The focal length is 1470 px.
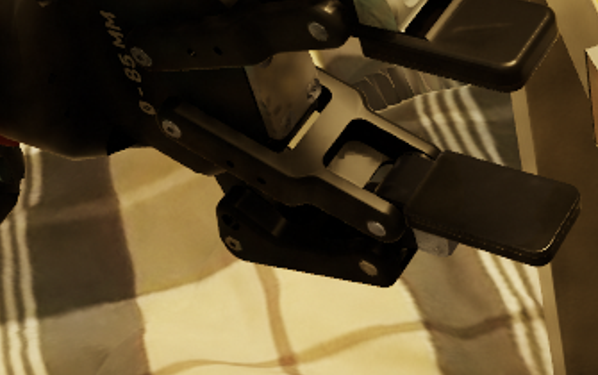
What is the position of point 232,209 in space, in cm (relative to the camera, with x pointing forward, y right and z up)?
(39.2, -1.8, -0.6)

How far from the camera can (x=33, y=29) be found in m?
0.354

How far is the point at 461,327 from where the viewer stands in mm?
833

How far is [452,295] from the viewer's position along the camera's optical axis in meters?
0.844

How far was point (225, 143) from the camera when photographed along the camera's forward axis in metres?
0.361

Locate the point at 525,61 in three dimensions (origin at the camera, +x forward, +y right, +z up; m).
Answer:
(0.293, 0.045, 0.025)

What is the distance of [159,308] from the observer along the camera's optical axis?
87.2 cm

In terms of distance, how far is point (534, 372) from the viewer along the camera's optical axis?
0.810 metres

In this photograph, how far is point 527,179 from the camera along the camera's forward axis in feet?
1.142

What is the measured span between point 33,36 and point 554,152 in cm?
28.7

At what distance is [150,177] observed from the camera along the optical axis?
93.2cm

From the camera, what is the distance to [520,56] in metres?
0.293

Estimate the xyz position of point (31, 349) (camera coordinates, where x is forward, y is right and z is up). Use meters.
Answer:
(0.848, -0.154, -0.093)
